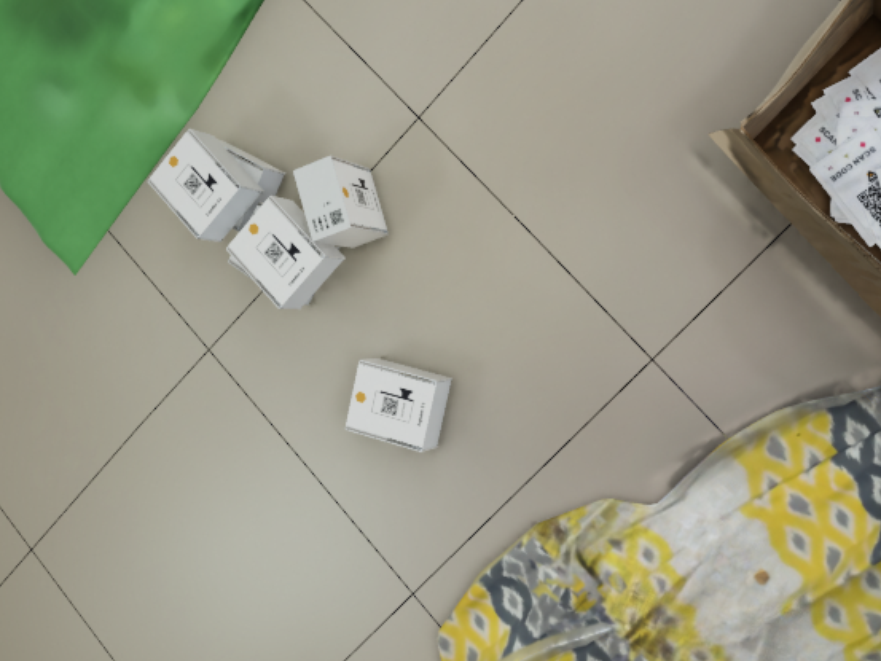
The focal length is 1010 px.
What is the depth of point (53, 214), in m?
2.02
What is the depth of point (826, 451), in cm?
155.3
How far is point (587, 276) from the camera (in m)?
1.68
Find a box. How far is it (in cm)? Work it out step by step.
Location: (389, 392)
Edges: (352, 393), (442, 416)
Size in the image = sqrt((442 - 352)**2 + (416 - 393)**2) = 93 px
Actual size ~ 16.0 cm
Distance from the camera = focal length * actual size / size in the image = 1010 * 16.0 / 93 = 173.8 cm
